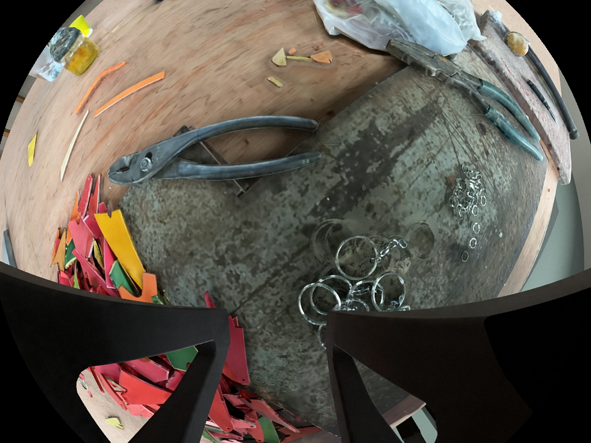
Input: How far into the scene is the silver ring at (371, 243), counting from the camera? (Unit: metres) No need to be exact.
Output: approx. 0.12 metres
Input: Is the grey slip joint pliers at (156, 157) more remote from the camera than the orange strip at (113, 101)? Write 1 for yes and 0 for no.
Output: 0
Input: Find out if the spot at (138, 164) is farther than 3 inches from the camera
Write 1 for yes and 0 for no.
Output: 1
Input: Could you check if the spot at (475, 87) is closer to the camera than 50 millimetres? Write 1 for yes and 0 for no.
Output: 0
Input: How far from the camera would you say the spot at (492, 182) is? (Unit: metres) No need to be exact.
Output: approx. 0.12 metres
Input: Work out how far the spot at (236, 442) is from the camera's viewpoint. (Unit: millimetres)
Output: approx. 128 millimetres
